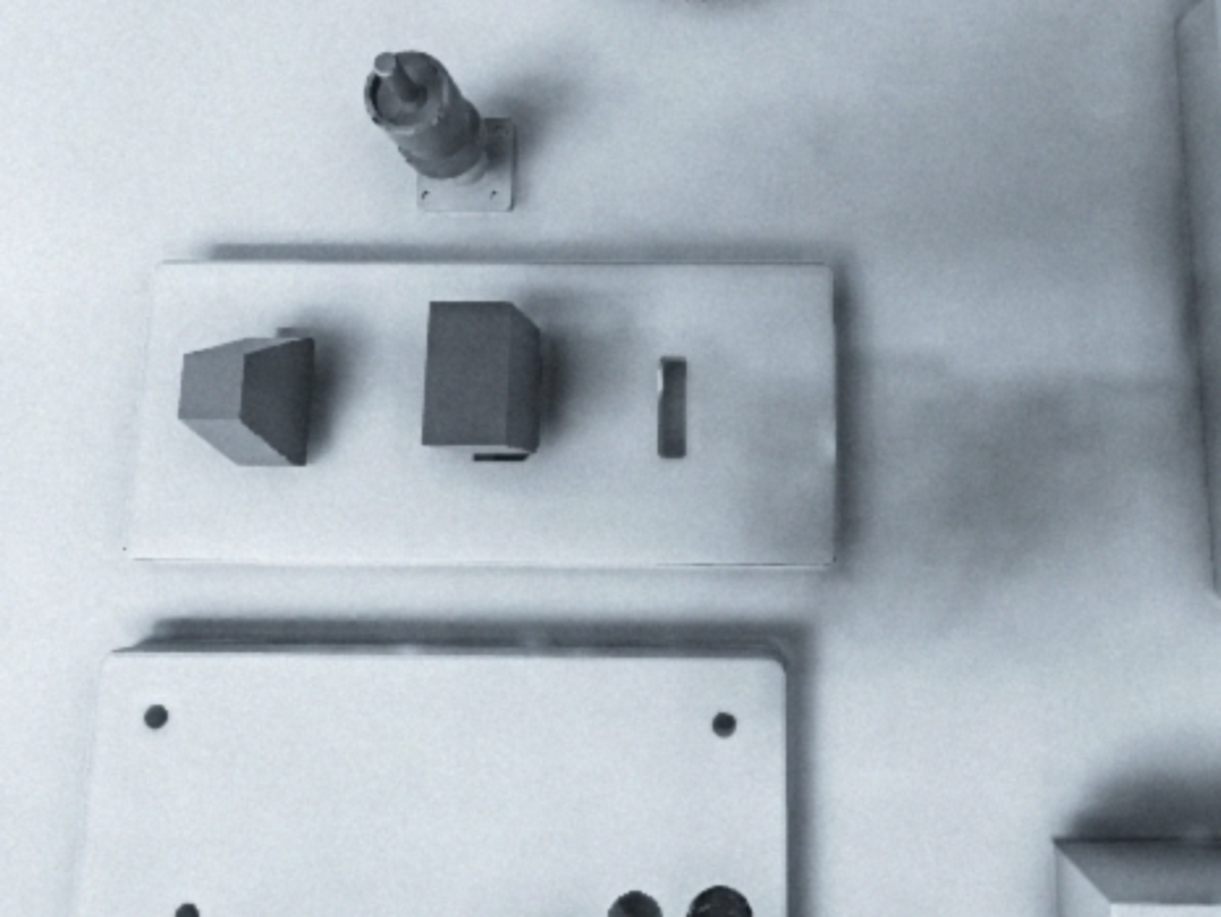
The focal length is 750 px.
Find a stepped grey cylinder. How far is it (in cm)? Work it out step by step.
Pixel: (438, 142)
Endpoints: (378, 55), (468, 169)
Size in the image = √((468 − 378)² + (169 − 55)²) = 145 px
True size ≈ 2.2 cm
Depth = focal length × true size / size in the image = 750 × 2.2 / 145 = 11.4 cm
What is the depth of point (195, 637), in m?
0.129
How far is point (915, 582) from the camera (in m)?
0.129
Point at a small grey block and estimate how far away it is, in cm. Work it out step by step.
Pixel: (465, 415)
Endpoints: (480, 301), (480, 452)
Size in the image = 452 − 301 = 151 px
True size ≈ 2.2 cm
Depth = focal length × true size / size in the image = 750 × 2.2 / 151 = 10.9 cm
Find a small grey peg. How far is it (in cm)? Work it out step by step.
Pixel: (239, 394)
Endpoints: (246, 337), (246, 466)
Size in the image = 466 − 337 = 129 px
True size ≈ 2.0 cm
Depth = focal length × true size / size in the image = 750 × 2.0 / 129 = 11.6 cm
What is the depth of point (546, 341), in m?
0.127
